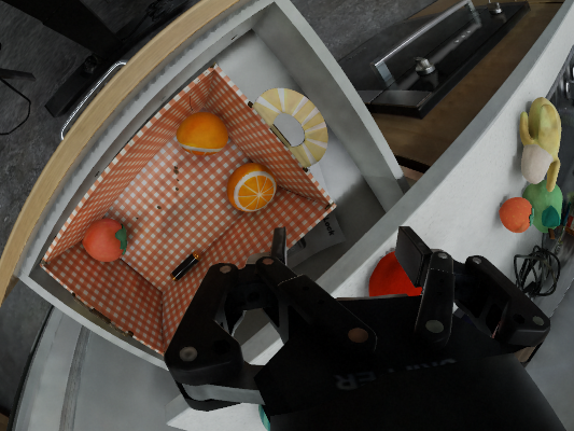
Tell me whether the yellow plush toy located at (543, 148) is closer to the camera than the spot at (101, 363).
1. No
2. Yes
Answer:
2
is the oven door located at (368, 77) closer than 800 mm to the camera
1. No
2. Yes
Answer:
2
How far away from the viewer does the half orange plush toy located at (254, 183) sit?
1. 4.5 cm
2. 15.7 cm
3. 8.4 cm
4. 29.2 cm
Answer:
4
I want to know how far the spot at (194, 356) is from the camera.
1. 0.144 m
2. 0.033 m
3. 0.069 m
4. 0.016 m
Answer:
3
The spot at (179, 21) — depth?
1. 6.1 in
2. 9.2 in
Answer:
1
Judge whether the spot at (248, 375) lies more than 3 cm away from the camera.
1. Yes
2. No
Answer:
1
